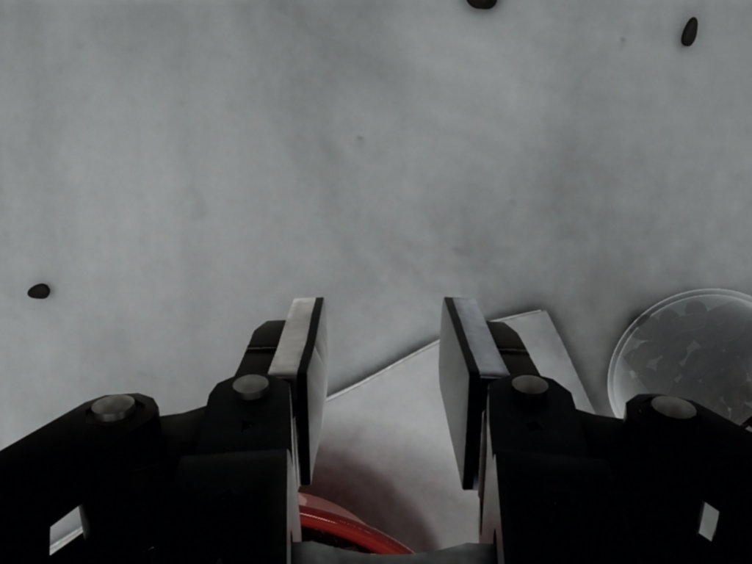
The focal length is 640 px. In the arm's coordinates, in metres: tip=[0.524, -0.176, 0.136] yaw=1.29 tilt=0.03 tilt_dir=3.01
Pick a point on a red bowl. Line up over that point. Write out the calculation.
Red bowl: pixel (346, 524)
Going straight down, the gripper lands at: (382, 233)
Gap right in the image ≈ -0.012 m
Gap up in the image ≈ -0.081 m
Image right, in the arm's axes = (cos(yaw), sin(yaw)) = (cos(1.29), sin(1.29)) = (0.277, 0.961)
Image up, in the arm's axes = (-sin(yaw), cos(yaw)) = (-0.961, 0.277)
Move = gap right × image right + gap up × image up = -0.012 × (0.277, 0.961) + (-0.081) × (-0.961, 0.277) = (0.075, -0.034) m
Goal = tip + move = (0.524, -0.176) + (0.075, -0.034) = (0.599, -0.210) m
Distance to move = √(0.075² + (-0.034)²) = 0.082 m
Lined up already (within 0.02 m)? 0.082 ≥ 0.02, so no
